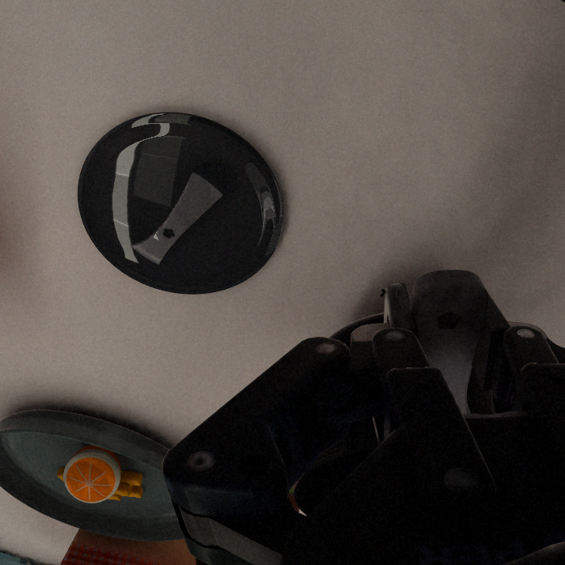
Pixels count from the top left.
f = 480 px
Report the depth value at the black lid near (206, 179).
About 224mm.
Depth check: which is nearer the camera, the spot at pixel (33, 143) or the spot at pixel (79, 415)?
The spot at pixel (33, 143).
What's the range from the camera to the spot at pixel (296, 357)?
About 116mm.
